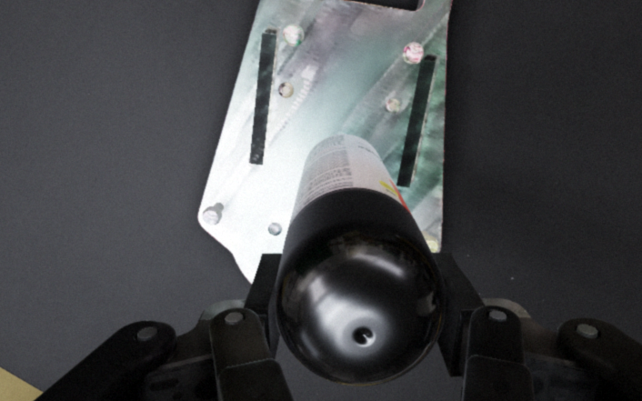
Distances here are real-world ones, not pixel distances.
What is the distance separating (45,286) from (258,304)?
343mm

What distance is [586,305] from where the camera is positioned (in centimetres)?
38.0

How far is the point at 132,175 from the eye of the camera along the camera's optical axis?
0.35 m

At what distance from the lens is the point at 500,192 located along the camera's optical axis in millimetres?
353

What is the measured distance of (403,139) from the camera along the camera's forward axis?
1.053 ft

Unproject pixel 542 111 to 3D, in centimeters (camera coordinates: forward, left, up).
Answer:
(33.5, -17.0, 6.8)

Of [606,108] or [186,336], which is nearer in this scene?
[186,336]

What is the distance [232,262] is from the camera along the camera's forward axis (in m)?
0.37

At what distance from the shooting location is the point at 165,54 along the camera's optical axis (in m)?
0.33

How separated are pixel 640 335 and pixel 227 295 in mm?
368

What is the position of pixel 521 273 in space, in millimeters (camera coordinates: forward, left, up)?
(372, -171, -62)

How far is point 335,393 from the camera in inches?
16.02

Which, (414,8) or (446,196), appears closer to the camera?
(414,8)

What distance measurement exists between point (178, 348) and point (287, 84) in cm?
23.7

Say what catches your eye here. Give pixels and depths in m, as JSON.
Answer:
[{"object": "black lid", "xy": [335, 321], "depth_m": 0.115}, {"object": "cylindrical container", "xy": [357, 159], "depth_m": 0.208}]

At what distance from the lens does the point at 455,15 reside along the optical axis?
1.038 feet

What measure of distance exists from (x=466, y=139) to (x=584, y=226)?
127mm

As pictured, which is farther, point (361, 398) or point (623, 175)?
point (361, 398)
